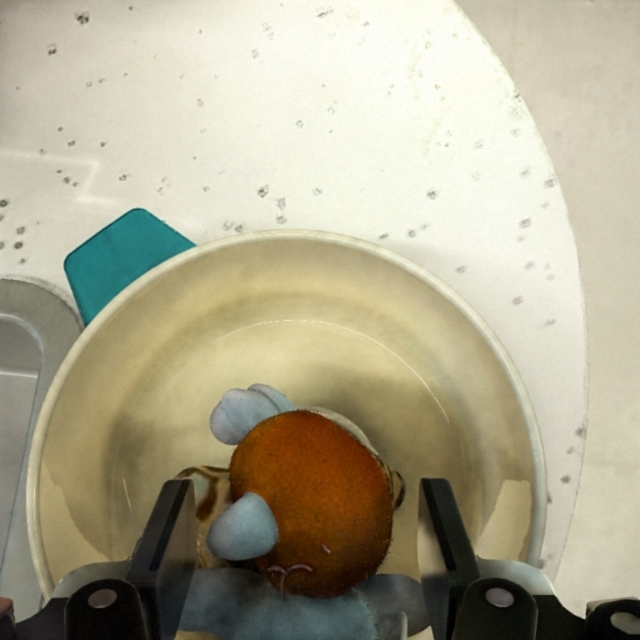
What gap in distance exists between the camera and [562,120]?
0.883 m

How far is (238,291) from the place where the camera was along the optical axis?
214mm

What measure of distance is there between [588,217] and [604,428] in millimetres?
258

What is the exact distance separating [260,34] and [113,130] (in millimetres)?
66

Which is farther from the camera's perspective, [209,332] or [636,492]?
[636,492]

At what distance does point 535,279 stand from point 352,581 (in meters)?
0.131

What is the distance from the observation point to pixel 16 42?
10.26 inches

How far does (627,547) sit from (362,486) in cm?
71.9

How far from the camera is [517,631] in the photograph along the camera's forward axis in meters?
0.105

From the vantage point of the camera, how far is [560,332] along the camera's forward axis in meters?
0.235

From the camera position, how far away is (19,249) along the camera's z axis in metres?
0.241

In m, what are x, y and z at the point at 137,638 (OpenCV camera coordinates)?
(-0.027, 0.048, 0.104)

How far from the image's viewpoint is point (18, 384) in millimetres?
297

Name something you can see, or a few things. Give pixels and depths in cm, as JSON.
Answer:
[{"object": "plush toy", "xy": [300, 489], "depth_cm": 15.0}]

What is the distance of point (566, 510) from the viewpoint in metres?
0.221

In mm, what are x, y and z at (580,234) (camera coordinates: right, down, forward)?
(318, -104, 846)

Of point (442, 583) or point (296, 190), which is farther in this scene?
point (296, 190)

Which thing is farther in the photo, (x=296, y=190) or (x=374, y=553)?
(x=296, y=190)
